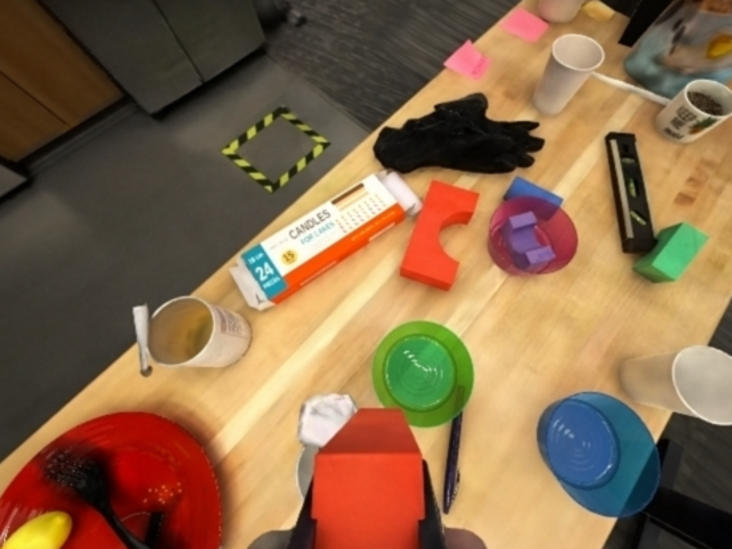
what is the distance from camera to the black torpedo level near [617, 152] minus the distance to the red block near [380, 501]
Report lengths in mm.
Answer: 351
Is the blue bowl near [621, 456] or the black glove near [489, 150] the nearer one?
Answer: blue bowl
i need the depth for the spot at pixel [164, 436]
Report lengths in mm.
Answer: 355
Can you estimate how far the red block near [380, 501] is from the blue bowl near [621, 456]? Report lengths in mm.
Answer: 403
does the spot at pixel [65, 374] exceed 890 mm in distance from the camera
Yes or no?
Answer: yes
Checking: how far is the spot at pixel [71, 350] from the black glove near [489, 150]? Report lengths in mm.
Answer: 2004
